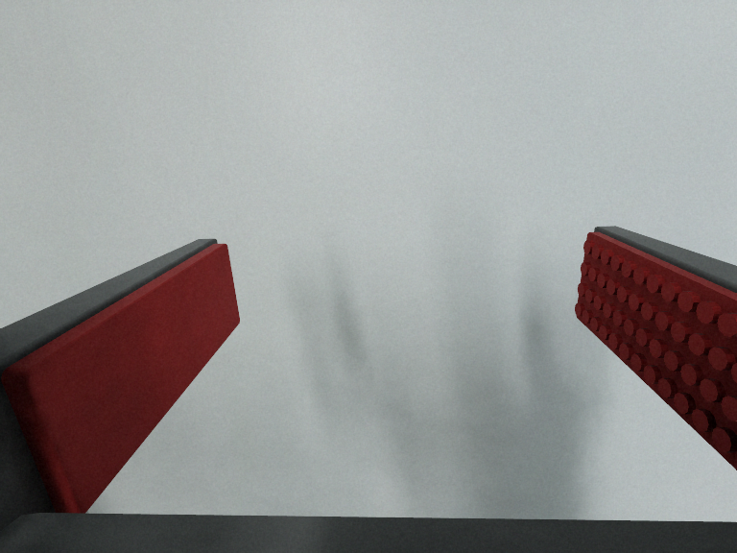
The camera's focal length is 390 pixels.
Along the tool axis, the surface at <535, 19> sits beyond the tool tip by 8.5 cm.
In the camera picture, the jaws need to travel toward the surface at <665, 177> by going up.
The TCP must translate sideways to align with the surface at <556, 26>, by 6.4 cm to the right.
For the fingers to line up with the surface at <535, 19>, the hand should shift 5.5 cm to the right.
The TCP must translate sideways to align with the surface at <665, 177>, by 12.2 cm to the right.
In the gripper's frame, the surface at <556, 26>'s up/down displacement from the approach line is 7.6 cm up.
Ignoring sideways offset, the surface at <556, 26> is ahead of the fingertips along the tool axis by 8.5 cm.
